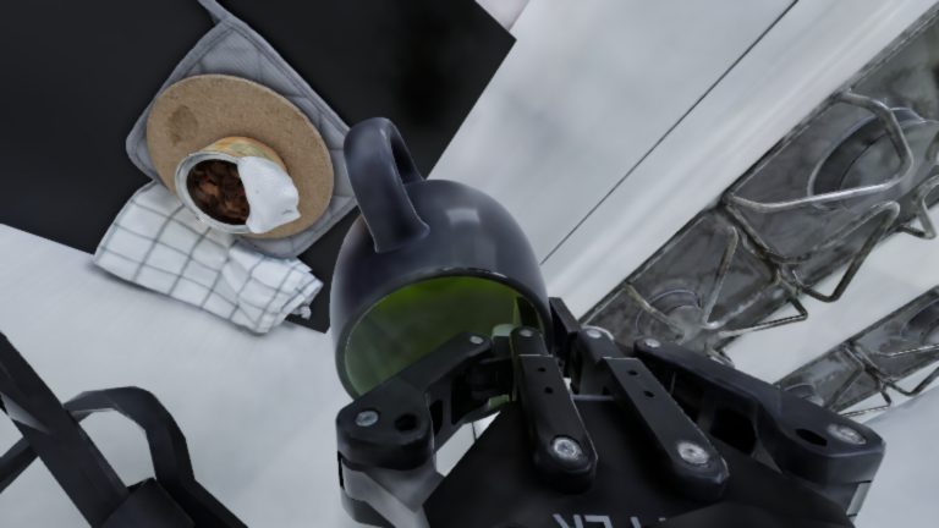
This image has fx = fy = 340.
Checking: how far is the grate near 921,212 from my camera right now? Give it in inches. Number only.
12.4
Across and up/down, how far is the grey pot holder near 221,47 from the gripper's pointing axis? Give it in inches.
left 10.9, then up 7.2
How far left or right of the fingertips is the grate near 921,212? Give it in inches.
right 15.1
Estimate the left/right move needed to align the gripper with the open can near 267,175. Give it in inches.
left 9.1
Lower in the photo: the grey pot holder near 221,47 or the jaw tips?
the jaw tips
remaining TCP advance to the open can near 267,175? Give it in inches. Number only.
7.1
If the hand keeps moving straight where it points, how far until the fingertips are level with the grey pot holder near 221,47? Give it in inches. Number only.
8.4
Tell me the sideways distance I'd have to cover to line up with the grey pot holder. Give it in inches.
left 10.9
